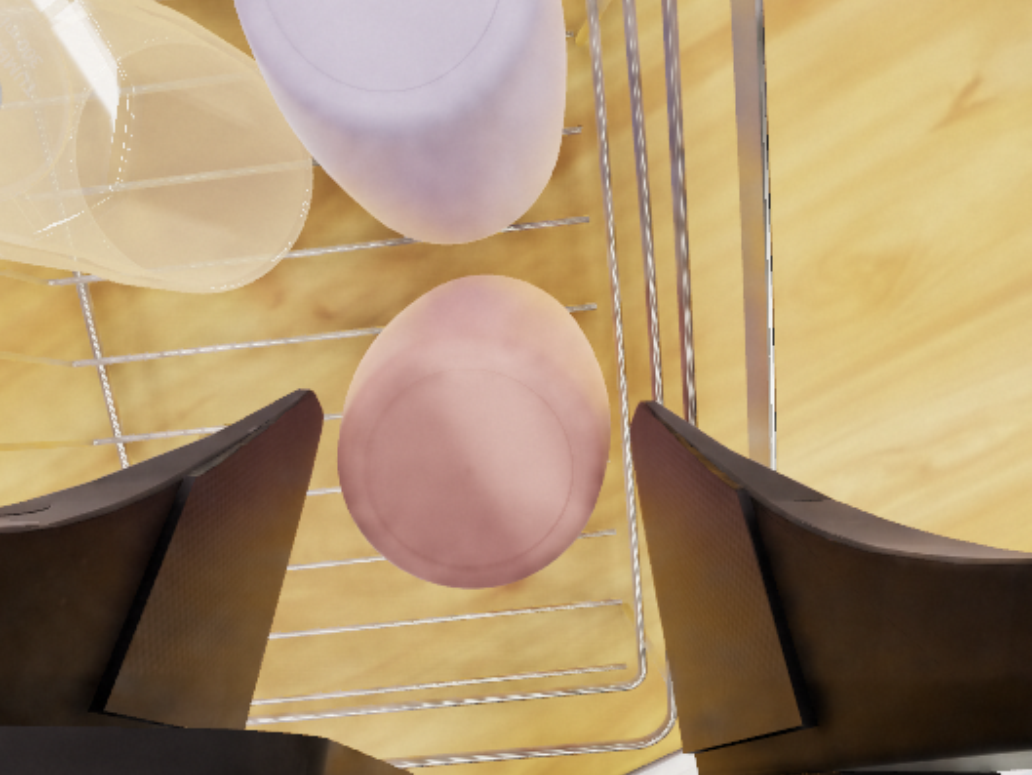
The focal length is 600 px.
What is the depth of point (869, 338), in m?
0.246
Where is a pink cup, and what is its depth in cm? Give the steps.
Location: (514, 405)
Endpoints: (339, 432), (610, 432)
Span in pixels = 610 - 339 = 271 px
Physical span ~ 5.4 cm
Depth = focal length * physical span / span in pixels = 600 * 5.4 / 271 = 12.0 cm
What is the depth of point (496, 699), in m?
0.251
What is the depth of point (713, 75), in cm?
22.6
